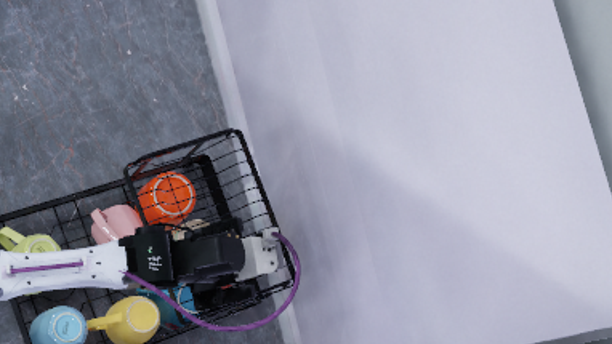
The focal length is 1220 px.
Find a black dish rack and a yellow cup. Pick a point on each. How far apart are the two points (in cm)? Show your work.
Black dish rack: pixel (210, 184), depth ≈ 214.5 cm
Yellow cup: pixel (143, 325), depth ≈ 195.1 cm
Difference in the image plane ≈ 25.1 cm
Depth difference = 214.5 − 195.1 = 19.4 cm
Total distance = √(difference in the image plane² + depth difference²) = √(25.1² + 19.4²) = 31.7 cm
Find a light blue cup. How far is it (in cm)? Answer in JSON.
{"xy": [56, 325], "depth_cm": 190.0}
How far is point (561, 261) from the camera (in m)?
1.429
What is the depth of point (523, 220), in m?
1.487
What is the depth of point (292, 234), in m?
2.145
